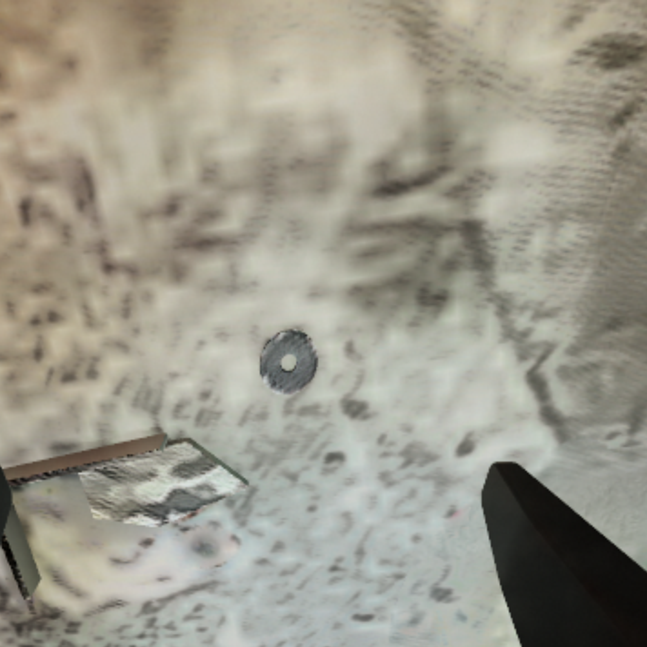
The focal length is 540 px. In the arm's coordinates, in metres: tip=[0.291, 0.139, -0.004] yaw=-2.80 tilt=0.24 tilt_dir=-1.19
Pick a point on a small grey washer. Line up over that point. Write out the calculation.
Small grey washer: pixel (297, 377)
Spot straight below the gripper: (263, 329)
Gap right in the picture ≈ 0.012 m
Gap up in the picture ≈ -0.017 m
Picture right, in the arm's axes = (cos(yaw), sin(yaw)) = (cos(-2.80), sin(-2.80)) = (-0.942, -0.335)
Picture up, in the arm's axes = (-sin(yaw), cos(yaw)) = (0.335, -0.942)
Move = gap right * picture right + gap up * picture up = 0.012 * (-0.942, -0.335) + (-0.017) * (0.335, -0.942) = (-0.017, 0.012) m
New position = tip + move = (0.291, 0.139) + (-0.017, 0.012) = (0.274, 0.151) m
Length of the move = sqrt((-0.017)^2 + 0.012^2) = 0.021 m
Lined up before moving (within 0.02 m)? 0.021 >= 0.02, so no
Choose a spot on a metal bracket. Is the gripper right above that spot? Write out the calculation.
Metal bracket: pixel (186, 469)
Spot straight below the gripper: (263, 329)
Gap right in the picture ≈ -0.030 m
Gap up in the picture ≈ -0.053 m
Picture right, in the arm's axes = (cos(yaw), sin(yaw)) = (cos(-2.80), sin(-2.80)) = (-0.942, -0.335)
Picture up, in the arm's axes = (-sin(yaw), cos(yaw)) = (0.335, -0.942)
Move = gap right * picture right + gap up * picture up = -0.030 * (-0.942, -0.335) + (-0.053) * (0.335, -0.942) = (0.011, 0.060) m
New position = tip + move = (0.291, 0.139) + (0.011, 0.060) = (0.302, 0.199) m
Length of the move = sqrt(0.011^2 + 0.060^2) = 0.061 m
Lined up (within 0.02 m)? 0.061 >= 0.02, so no
